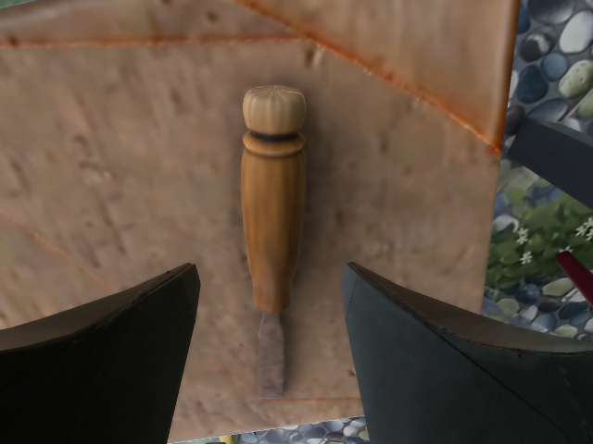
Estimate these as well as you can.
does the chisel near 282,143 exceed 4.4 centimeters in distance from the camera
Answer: Yes.
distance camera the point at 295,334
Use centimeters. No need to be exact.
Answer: 18 centimeters.
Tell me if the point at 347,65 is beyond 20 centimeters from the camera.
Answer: No.
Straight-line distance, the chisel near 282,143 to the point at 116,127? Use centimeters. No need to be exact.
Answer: 6 centimeters.
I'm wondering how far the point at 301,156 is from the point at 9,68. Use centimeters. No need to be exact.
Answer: 9 centimeters.
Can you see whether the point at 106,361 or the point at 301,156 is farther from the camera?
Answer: The point at 301,156.
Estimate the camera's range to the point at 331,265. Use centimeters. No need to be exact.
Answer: 16 centimeters.
